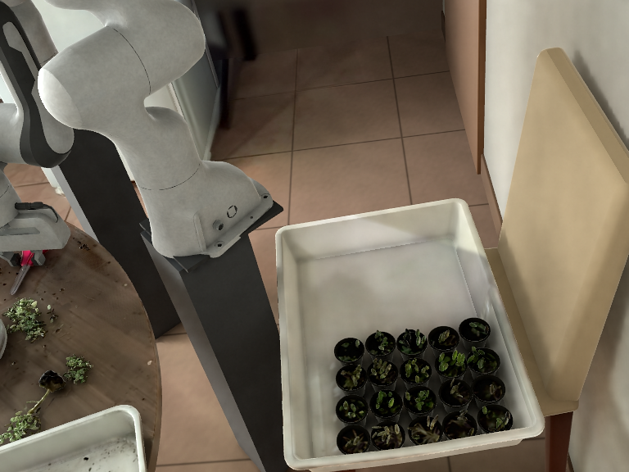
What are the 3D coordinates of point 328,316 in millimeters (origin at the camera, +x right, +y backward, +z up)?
(29, -1371, -164)

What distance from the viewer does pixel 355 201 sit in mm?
2344

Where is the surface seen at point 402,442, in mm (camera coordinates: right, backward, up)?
(143, -1098, -336)

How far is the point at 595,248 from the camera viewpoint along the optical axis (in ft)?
3.085

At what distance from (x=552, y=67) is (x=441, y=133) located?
147.4 centimetres

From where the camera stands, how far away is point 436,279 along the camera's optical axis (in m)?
1.396

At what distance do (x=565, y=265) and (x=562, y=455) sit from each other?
18.64 inches

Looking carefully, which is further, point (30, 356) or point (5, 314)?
point (5, 314)

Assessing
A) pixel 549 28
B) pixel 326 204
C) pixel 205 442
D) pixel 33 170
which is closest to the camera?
pixel 549 28

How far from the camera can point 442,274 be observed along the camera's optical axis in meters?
1.402

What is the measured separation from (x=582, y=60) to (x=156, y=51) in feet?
2.206

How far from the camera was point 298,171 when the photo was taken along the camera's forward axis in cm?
251.7

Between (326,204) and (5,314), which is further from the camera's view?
(326,204)

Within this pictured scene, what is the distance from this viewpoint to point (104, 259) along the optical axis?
3.858 feet

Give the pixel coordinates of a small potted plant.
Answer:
(454, 394)

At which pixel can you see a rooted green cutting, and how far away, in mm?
(54,381), 973 mm

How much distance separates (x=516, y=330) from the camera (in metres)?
1.279

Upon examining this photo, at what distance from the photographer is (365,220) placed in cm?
145.1

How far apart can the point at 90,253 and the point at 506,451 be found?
3.506ft
